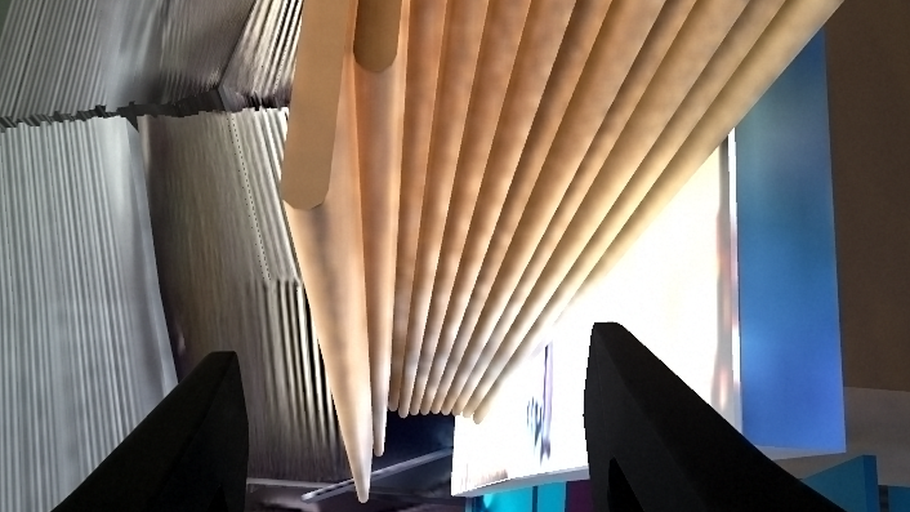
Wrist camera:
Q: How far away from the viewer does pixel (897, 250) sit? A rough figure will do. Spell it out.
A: thirty-four centimetres
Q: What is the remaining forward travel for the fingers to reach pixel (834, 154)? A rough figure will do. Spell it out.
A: twenty-two centimetres
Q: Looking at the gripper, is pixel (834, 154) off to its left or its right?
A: right
